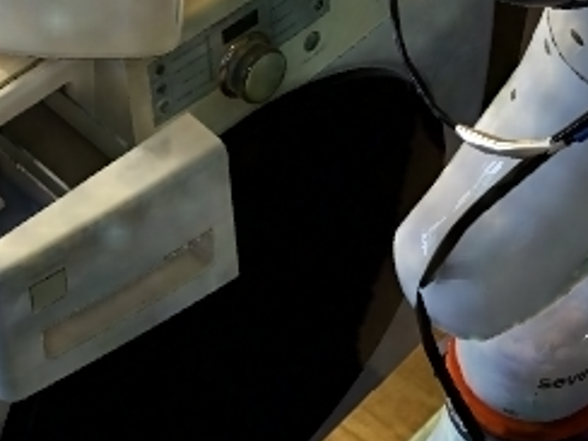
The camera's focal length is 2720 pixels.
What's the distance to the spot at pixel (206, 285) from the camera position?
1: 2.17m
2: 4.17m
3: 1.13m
1
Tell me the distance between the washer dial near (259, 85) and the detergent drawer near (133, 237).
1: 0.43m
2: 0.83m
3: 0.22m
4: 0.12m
3
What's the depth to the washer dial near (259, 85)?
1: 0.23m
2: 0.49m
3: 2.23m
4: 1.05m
3
